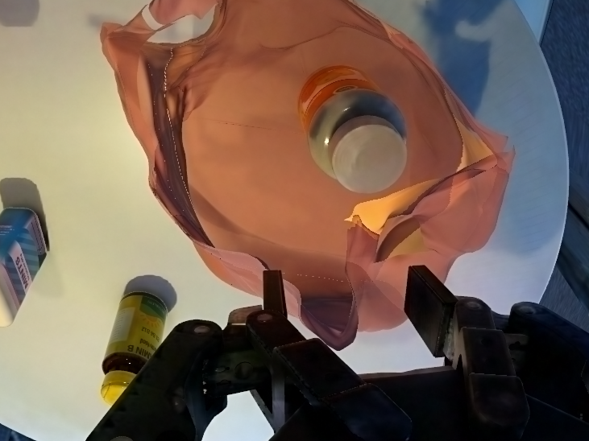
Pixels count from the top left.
### Along the gripper's forward direction, how far do the fingertips have left to the blue mint box @ (7, 261) in inches? Number only.
4

### Where is the blue mint box @ (7, 261) left-right relative to the gripper fingers, and how far in inches?
left by 9

### How much further along its pointing direction must the tool tip go to reach the level of the spot at (327, 152) in inches? Number only.
3

### Exercise: find the lateral displacement from the fingertips to the spot at (170, 240). In inches, please.
left by 4

